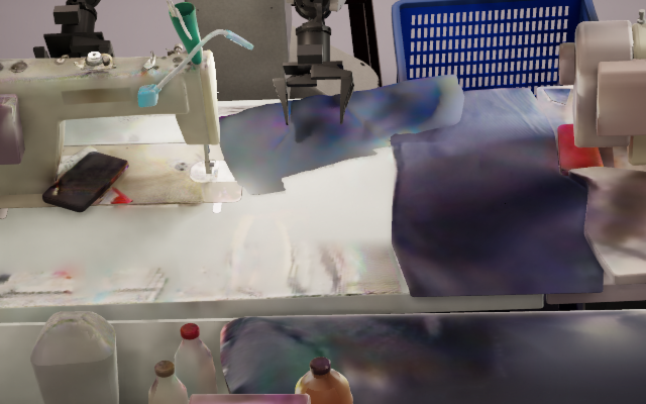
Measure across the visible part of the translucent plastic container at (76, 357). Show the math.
Physical size ≈ 13.5 cm
Endpoints: (30, 357), (116, 357)
Size in the image = 116 − 30 = 86 px
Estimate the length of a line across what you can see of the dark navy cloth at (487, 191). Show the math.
Physical size ≈ 32.0 cm
Endpoints: (392, 194), (586, 189)
Size in the image = √((586 − 392)² + (194 − 189)²) = 194 px
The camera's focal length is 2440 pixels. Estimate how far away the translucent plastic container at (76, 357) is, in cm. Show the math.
Distance = focal length × physical size / size in the image = 2440 × 13.5 / 86 = 383.0 cm
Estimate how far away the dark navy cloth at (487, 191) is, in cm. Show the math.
Distance = focal length × physical size / size in the image = 2440 × 32.0 / 194 = 402.5 cm
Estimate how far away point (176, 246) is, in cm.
398.5
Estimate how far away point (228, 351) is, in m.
3.763
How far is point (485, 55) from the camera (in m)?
4.857
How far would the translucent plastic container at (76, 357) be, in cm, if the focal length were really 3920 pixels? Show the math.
Distance = focal length × physical size / size in the image = 3920 × 13.5 / 86 = 615.3 cm
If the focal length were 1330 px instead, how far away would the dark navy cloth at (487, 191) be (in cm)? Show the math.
Distance = focal length × physical size / size in the image = 1330 × 32.0 / 194 = 219.4 cm
